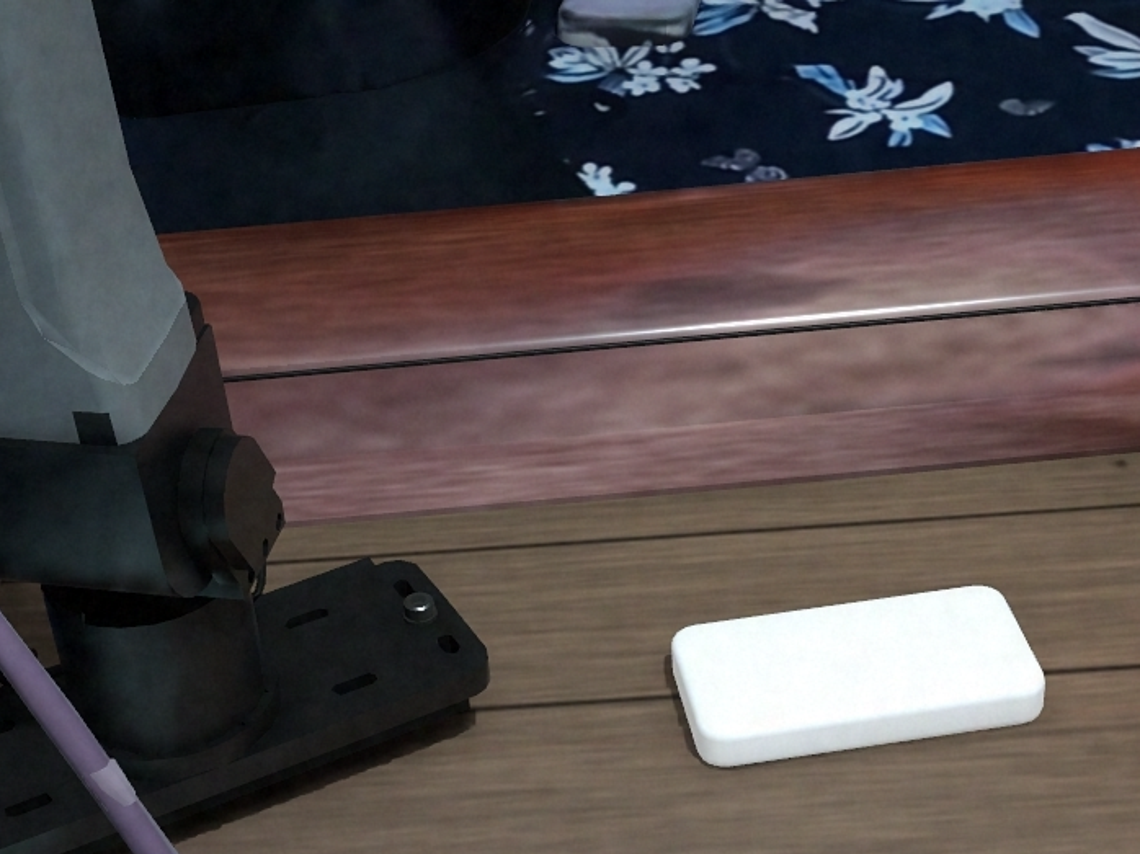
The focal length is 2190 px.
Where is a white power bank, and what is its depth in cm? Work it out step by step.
Pixel: (819, 676)
Opposite edges: (681, 700), (1032, 650)
Size in pixels = √((1032 - 681)² + (700 - 650)²) = 355 px
Real size ≈ 11.8 cm
Distance = focal length × real size / size in pixels = 2190 × 11.8 / 355 = 72.8 cm
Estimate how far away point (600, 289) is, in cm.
86.6
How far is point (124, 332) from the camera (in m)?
0.569
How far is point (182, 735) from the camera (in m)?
0.674
